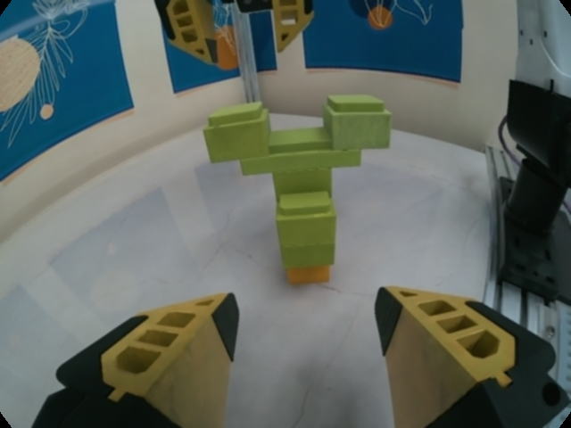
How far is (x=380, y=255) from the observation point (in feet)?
0.64

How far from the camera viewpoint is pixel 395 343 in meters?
0.07

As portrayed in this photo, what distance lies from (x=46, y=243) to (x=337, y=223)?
0.46m

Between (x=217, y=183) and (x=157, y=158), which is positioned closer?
(x=217, y=183)

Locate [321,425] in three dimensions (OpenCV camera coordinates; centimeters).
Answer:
(2.0, 11.6, 9.4)

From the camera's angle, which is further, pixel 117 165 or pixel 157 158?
pixel 117 165

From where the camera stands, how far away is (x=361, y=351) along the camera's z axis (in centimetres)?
12.9

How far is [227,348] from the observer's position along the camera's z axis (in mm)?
77

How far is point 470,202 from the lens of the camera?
237 millimetres

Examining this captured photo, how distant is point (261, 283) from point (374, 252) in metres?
0.10

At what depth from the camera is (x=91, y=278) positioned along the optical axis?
198mm

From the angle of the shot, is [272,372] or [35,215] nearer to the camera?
[272,372]

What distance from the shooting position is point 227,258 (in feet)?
0.70

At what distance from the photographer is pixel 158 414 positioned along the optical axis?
32 millimetres

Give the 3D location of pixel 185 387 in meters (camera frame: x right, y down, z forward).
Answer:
(-0.025, 0.043, 0.045)

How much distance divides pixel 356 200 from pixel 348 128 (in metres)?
0.17

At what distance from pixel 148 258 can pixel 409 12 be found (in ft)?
2.11
